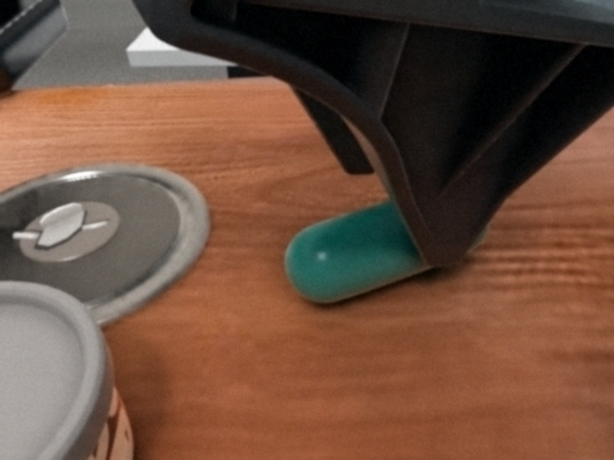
(1) The spot at pixel (298, 227) or the spot at pixel (423, 381), which one's closer?
Solution: spot at pixel (423, 381)
(2) What's the z-distance of the spot at pixel (394, 343) from the camera in centimetres? Round it.
Solution: 15
(3) Would you say the teal capsule-shaped toy at pixel (371, 247) or the spot at pixel (142, 222) is farther from the camera?
Solution: spot at pixel (142, 222)
(4) What is the depth value of the spot at pixel (556, 168) in centimetres? Round it.
Solution: 22
(5) Can you estimate how far the spot at pixel (142, 222) is from the teal capsule-shaped toy at pixel (371, 247) in centimetres? Round it.
Solution: 9
(6) please estimate depth for the spot at pixel (256, 450)
Use centimetres. Round it.
Solution: 13
